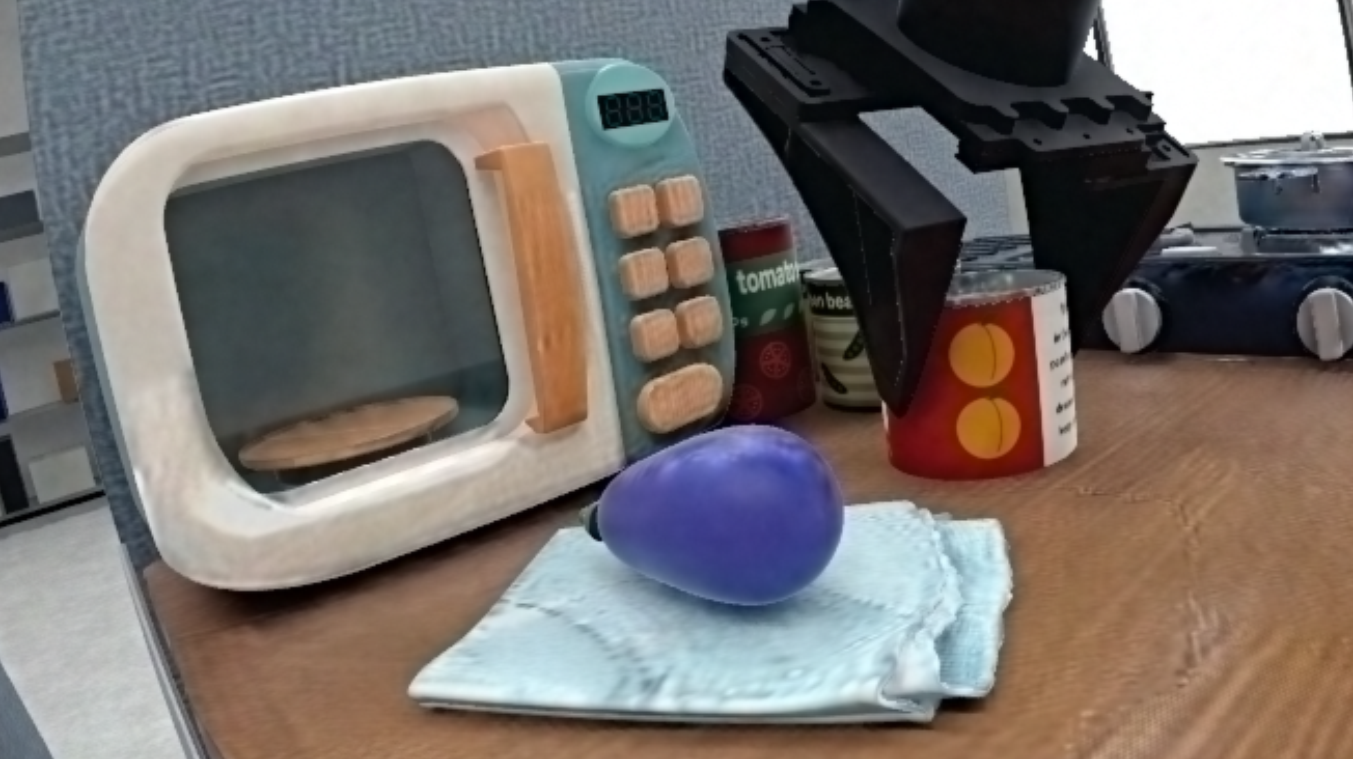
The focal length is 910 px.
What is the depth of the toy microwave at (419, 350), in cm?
28.5
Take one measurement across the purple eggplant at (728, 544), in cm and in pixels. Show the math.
Real span ≈ 3.9 cm
Opposite edges: (681, 441), (756, 605)
Span in the image = sqrt((756 - 681)^2 + (605 - 441)^2) = 180 px
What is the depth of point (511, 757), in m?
0.163
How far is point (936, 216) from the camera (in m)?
0.216
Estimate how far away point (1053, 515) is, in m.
0.227
